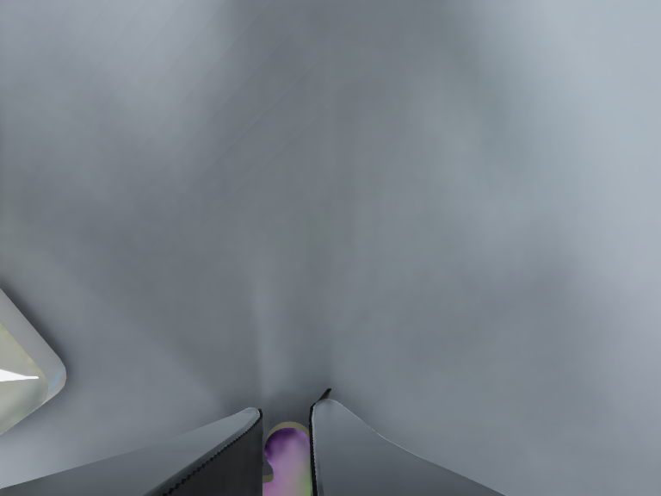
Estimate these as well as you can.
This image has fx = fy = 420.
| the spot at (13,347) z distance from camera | 7.5 cm |
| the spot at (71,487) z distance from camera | 3.2 cm |
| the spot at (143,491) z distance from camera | 3.1 cm |
